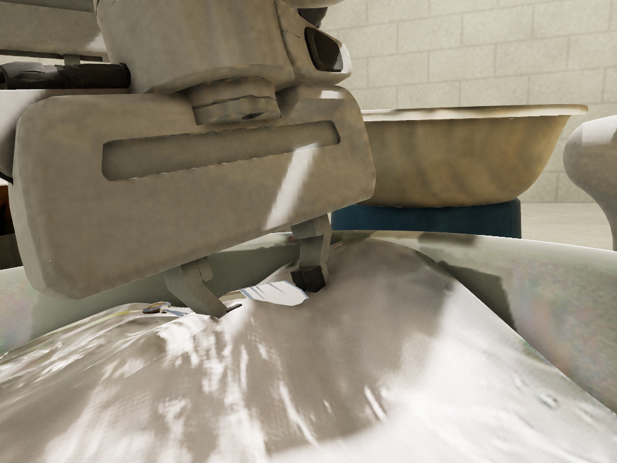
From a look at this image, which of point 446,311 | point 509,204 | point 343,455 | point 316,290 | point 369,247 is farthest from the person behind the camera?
point 509,204

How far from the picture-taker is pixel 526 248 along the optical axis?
7.34 inches

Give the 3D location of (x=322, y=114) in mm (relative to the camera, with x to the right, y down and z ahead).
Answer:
(8, -70, 236)

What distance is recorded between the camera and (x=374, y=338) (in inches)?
7.59

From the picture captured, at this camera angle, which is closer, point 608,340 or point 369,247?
point 608,340

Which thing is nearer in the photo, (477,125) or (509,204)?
(477,125)

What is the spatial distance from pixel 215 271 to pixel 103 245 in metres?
0.194

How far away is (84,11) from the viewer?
39.0 centimetres

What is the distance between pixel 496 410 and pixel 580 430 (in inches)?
1.02

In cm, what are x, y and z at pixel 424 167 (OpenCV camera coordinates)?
(10.5, -5.8, 35.6)

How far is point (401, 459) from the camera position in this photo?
5.52 inches

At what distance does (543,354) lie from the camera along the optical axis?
173mm

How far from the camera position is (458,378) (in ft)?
0.533

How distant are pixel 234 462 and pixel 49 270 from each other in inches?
3.49

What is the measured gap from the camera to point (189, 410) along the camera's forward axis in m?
0.140

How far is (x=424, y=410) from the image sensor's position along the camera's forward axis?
0.512ft

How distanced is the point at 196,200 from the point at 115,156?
36mm
